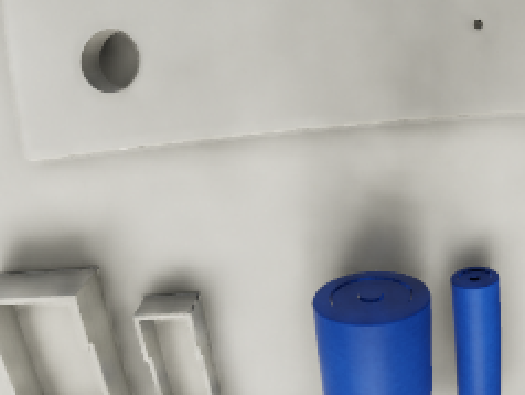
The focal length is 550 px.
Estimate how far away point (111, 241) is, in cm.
16.2
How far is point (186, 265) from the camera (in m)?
0.165
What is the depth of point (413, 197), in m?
0.161
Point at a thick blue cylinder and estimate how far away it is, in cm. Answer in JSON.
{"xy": [373, 334], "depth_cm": 13.6}
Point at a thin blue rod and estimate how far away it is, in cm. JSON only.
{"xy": [477, 312], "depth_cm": 15.6}
